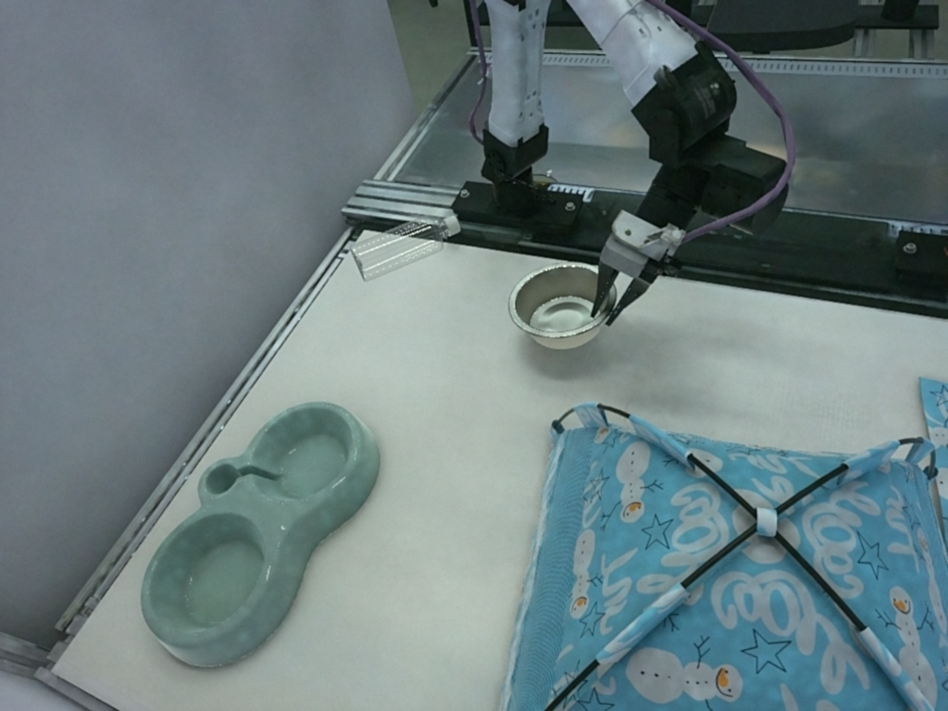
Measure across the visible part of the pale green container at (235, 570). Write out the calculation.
True size ~ 15.7 cm
Endpoints: (197, 488), (307, 564)
Size in pixels = sqrt((307 - 197)**2 + (564 - 488)**2) = 134 px
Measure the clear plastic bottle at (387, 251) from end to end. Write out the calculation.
True size ~ 14.9 cm
Endpoints: (356, 264), (447, 227)
Size in pixels = sqrt((447 - 356)**2 + (264 - 227)**2) = 98 px
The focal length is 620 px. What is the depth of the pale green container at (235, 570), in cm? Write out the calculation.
Depth = focal length * true size / size in pixels = 620 * 15.7 / 134 = 72.6 cm
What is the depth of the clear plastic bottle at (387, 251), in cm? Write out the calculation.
Depth = focal length * true size / size in pixels = 620 * 14.9 / 98 = 94.3 cm
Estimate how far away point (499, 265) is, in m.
0.925
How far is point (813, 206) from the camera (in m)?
0.883
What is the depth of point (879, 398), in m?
0.690
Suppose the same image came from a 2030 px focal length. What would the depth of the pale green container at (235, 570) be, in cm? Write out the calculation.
Depth = focal length * true size / size in pixels = 2030 * 15.7 / 134 = 237.8 cm
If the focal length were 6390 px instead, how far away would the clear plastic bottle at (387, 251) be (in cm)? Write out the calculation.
Depth = focal length * true size / size in pixels = 6390 * 14.9 / 98 = 971.5 cm
